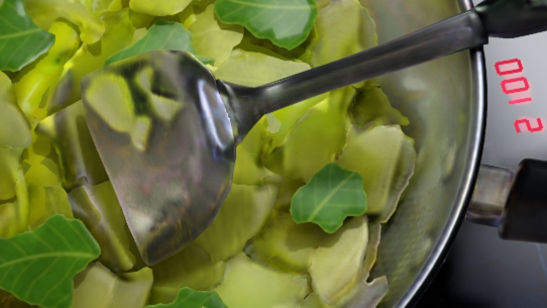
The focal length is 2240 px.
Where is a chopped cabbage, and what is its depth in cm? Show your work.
Position in the image: (298, 150)
Edge pixels: (265, 166), (387, 96)
Span in the image = sqrt((387 - 265)**2 + (166 - 96)**2) = 141 px
True span ~ 6.5 cm
Depth = focal length * true span / span in the image = 2240 * 6.5 / 141 = 103.3 cm
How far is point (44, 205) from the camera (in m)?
0.99
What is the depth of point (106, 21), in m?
1.01
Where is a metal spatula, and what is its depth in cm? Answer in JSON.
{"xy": [166, 184], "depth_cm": 95.0}
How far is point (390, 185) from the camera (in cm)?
97.7
